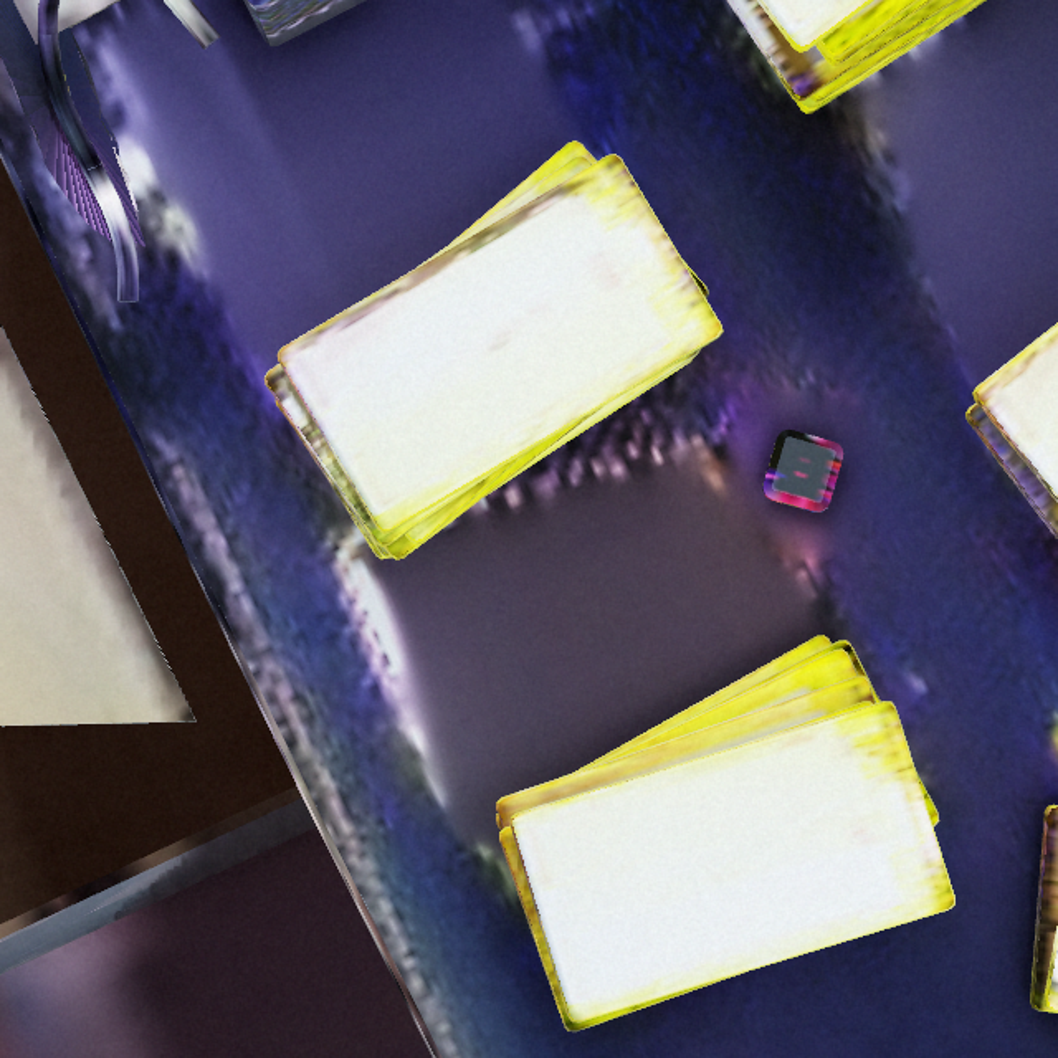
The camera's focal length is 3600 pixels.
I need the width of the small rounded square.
Roughly 2.0 cm

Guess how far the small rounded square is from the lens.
Roughly 106.3 cm

